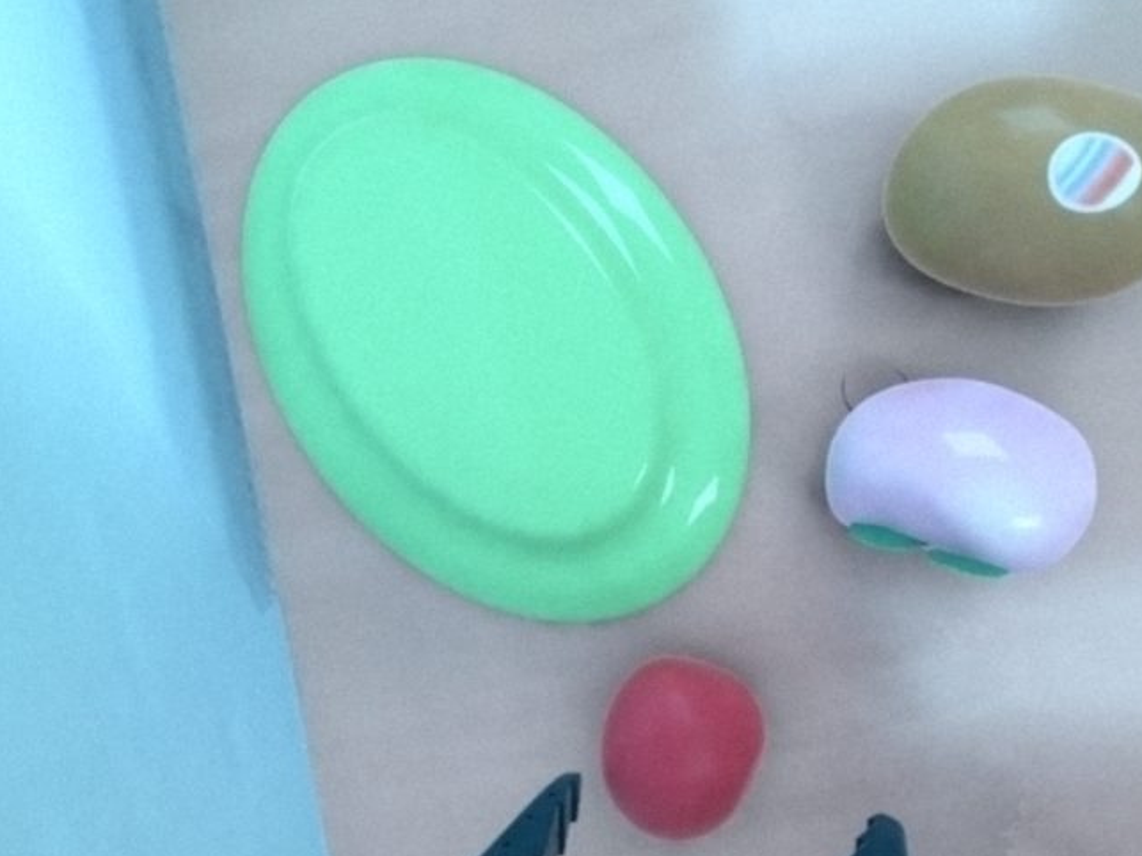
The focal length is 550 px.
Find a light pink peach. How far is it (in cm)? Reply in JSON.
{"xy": [935, 476], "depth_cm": 13.9}
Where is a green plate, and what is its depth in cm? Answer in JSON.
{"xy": [505, 379], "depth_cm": 18.6}
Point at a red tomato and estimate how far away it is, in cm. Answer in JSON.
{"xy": [659, 727], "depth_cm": 15.2}
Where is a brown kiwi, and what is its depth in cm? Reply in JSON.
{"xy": [988, 164], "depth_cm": 13.6}
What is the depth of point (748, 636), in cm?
19.4
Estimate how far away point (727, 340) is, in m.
0.19
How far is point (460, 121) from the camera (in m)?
0.19
